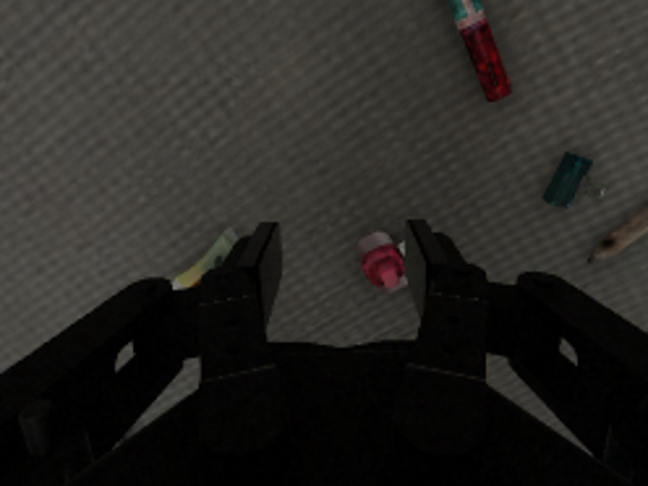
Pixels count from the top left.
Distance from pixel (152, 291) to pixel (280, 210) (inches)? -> Straight line: 7.3 in.
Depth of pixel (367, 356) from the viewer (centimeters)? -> Around 8.6 cm.
